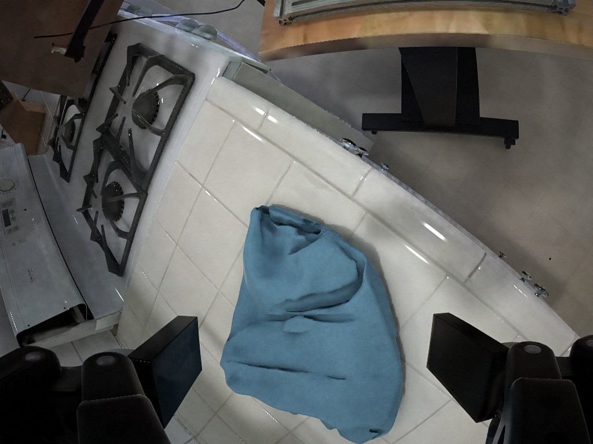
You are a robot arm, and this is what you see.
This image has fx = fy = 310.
Prompt: What lateral offset do the fingertips have to make up to be aligned with the blue cloth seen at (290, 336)? Measure in m.
Response: left by 0.014

Prompt: Work out how far the gripper fingertips are from pixel (285, 199). Measure in m. Just the number.
Response: 0.280

Prompt: how far forward along the approach axis is the blue cloth relative to the finger tips
Measure in m. Just the number.
Response: 0.200

Prompt: Is the tool tip closer to pixel (330, 363) or pixel (266, 210)?
Response: pixel (330, 363)

